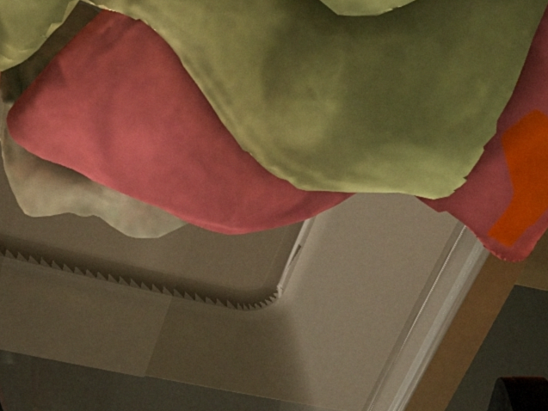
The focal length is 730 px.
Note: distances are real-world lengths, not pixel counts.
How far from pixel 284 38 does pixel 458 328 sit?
0.218 metres

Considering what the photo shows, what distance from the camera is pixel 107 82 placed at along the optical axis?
0.187 meters

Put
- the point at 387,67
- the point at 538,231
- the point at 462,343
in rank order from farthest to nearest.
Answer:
the point at 462,343
the point at 538,231
the point at 387,67

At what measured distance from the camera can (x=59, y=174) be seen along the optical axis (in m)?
0.235

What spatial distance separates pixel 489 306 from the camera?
1.121 ft

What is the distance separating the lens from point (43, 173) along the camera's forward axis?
0.234 meters

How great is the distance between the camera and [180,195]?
203mm

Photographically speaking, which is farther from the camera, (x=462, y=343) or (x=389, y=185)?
(x=462, y=343)

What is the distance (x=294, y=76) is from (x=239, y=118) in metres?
0.017

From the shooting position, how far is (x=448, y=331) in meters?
0.347

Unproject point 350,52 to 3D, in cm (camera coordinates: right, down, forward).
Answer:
(1.8, -3.6, 16.7)

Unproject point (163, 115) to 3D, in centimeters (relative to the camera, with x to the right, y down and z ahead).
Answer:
(-2.8, -2.3, 18.6)

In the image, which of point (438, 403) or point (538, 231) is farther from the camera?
point (438, 403)

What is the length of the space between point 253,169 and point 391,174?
41 mm

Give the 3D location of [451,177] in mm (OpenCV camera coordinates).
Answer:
(40, -6, 166)

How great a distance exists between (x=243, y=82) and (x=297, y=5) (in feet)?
0.074

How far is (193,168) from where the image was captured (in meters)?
0.195

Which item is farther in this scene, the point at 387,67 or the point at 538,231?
the point at 538,231

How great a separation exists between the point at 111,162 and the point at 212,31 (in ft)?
0.181

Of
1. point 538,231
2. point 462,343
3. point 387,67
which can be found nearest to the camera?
point 387,67

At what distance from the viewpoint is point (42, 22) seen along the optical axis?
0.469ft

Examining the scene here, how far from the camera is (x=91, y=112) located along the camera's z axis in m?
0.194

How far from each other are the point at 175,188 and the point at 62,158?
0.039 meters
